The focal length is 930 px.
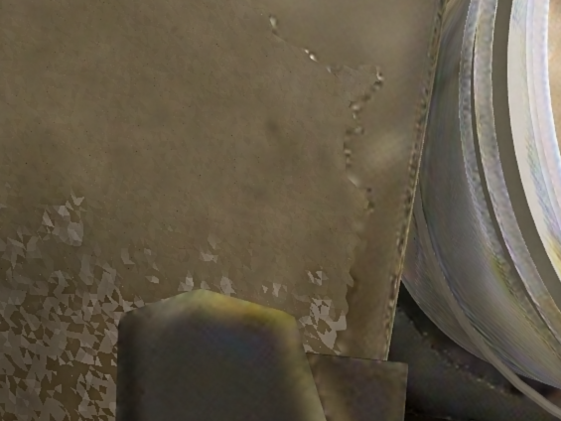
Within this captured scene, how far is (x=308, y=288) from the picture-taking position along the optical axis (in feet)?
0.640

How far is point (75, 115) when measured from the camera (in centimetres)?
19.0

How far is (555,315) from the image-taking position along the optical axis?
0.687 ft

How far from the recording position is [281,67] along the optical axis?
19.9 centimetres

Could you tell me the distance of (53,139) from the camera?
0.619 feet

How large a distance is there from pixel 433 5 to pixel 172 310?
118 millimetres

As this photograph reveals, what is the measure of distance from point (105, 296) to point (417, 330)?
0.652 feet

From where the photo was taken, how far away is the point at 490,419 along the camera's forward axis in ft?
1.193

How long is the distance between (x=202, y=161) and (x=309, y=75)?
3.0cm

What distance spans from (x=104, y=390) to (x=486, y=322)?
14.2 cm

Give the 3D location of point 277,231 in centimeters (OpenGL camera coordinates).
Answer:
(-0.1, -0.5, -19.5)

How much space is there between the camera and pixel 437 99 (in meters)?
0.271

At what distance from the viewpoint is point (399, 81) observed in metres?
0.205

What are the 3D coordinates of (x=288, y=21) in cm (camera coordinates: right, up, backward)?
(0.2, 4.0, -20.1)

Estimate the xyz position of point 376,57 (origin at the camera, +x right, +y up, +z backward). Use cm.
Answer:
(2.1, 3.3, -20.4)

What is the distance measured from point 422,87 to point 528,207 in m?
0.035

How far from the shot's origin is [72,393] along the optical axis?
184mm
